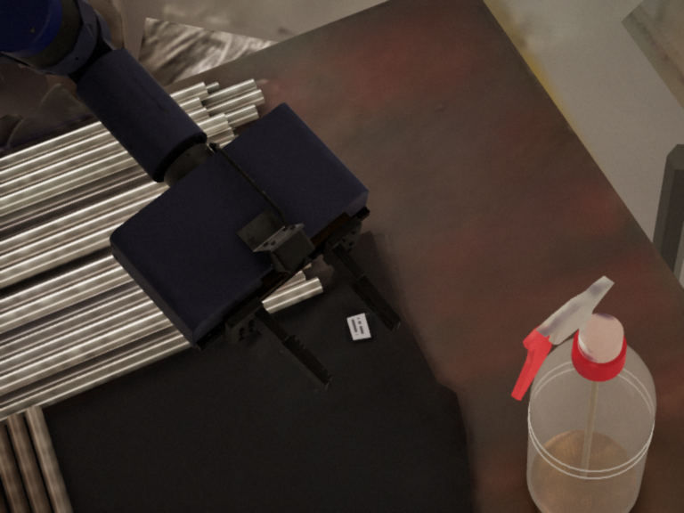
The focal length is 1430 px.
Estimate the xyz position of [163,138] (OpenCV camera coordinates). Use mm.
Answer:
(-116, -77, 930)

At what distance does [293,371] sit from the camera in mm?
1181

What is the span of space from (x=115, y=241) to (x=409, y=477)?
34.3cm

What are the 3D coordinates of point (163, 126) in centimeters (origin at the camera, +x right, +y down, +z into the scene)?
(-11.6, -8.4, 93.2)

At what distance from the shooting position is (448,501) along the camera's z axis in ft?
3.629

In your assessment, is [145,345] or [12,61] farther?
[145,345]

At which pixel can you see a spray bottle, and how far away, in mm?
[600,469], 982 mm

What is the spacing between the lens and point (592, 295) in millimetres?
883

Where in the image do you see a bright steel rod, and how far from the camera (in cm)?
[77,295], 120.2 cm

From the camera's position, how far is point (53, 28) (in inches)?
35.17

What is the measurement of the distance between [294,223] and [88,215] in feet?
1.245

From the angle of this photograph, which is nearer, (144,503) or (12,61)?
(12,61)

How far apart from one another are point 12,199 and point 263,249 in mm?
445

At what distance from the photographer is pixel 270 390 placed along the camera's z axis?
3.852 feet

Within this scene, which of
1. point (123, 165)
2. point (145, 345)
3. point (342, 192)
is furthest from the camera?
point (123, 165)

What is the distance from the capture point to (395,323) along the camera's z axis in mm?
914

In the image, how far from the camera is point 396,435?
3.742 feet

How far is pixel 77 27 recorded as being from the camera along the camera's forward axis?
923 millimetres

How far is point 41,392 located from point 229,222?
1.141 ft
